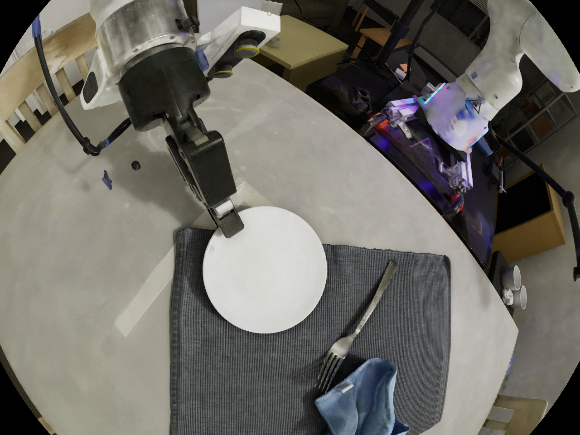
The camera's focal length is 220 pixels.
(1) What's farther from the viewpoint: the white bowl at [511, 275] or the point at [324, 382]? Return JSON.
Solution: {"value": "white bowl at [511, 275]"}
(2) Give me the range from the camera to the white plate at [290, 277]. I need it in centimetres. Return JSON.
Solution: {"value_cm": 24.2}
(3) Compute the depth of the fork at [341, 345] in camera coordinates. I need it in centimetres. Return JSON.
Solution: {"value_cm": 23.5}
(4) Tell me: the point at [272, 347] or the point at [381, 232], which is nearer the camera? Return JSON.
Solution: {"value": "point at [272, 347]"}
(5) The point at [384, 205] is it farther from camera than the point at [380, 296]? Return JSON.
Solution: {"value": true}
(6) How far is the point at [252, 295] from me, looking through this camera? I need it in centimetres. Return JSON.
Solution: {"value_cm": 22.4}
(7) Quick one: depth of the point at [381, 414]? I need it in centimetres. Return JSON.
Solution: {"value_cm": 16.4}
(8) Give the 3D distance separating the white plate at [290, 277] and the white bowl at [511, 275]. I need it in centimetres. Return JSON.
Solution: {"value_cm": 124.5}
